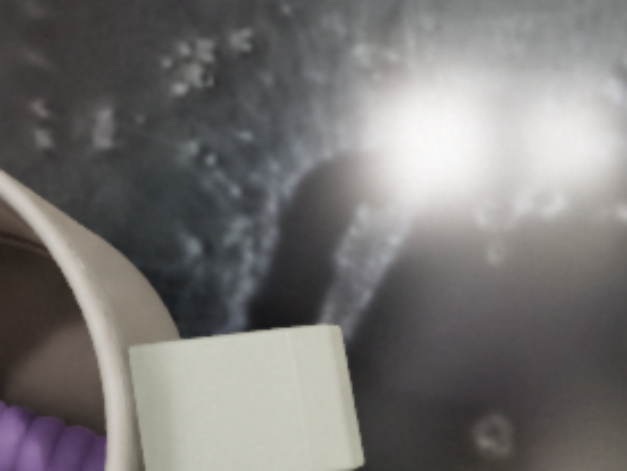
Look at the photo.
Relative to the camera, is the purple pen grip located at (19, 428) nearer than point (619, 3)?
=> Yep
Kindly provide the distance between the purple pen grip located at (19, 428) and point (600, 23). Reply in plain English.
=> The estimated distance from point (600, 23) to the purple pen grip located at (19, 428) is 15.6 cm.
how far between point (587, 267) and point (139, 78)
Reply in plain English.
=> Straight-line distance, point (587, 267) to point (139, 78): 10.8 cm.
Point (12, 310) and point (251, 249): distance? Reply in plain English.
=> Point (12, 310) and point (251, 249) are 5.3 cm apart.
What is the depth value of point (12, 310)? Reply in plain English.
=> In camera coordinates, point (12, 310) has a depth of 20.7 cm.
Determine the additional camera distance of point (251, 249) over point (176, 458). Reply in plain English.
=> Taking point (176, 458) as the reference, point (251, 249) is farther away by 9.3 cm.
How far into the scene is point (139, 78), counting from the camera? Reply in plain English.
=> The range from the camera to point (139, 78) is 23.0 cm.
